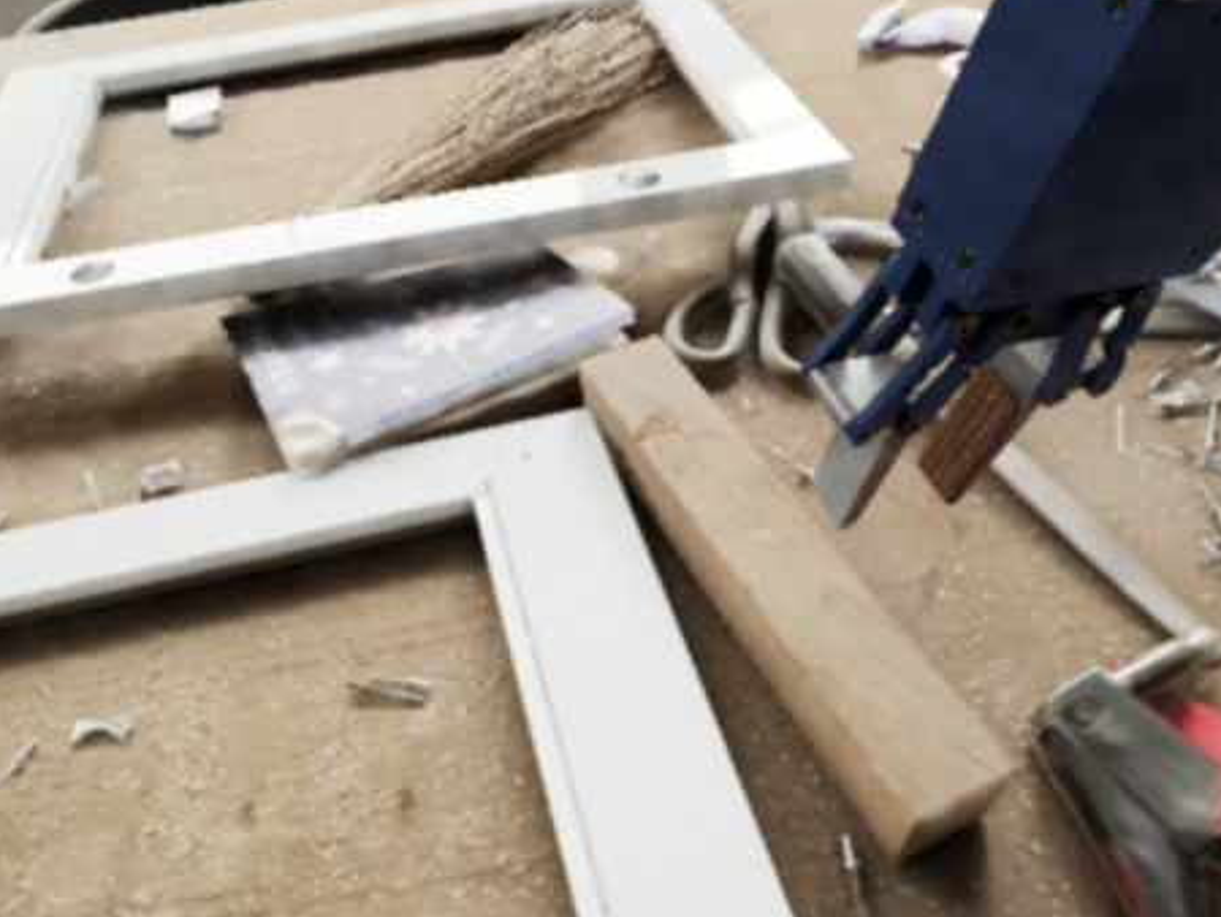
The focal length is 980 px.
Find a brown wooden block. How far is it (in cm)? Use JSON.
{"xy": [834, 628], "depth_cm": 40.6}
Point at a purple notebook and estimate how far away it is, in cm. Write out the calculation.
Pixel: (481, 345)
Endpoints: (255, 395), (630, 306)
Apparent span = √((630 − 255)² + (395 − 306)²) = 385 px
Real span ≈ 21.8 cm
Distance = focal length × real span / apparent span = 980 × 21.8 / 385 = 55.5 cm
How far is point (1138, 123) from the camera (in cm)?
21.9
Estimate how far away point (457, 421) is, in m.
0.540
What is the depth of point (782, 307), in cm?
59.0
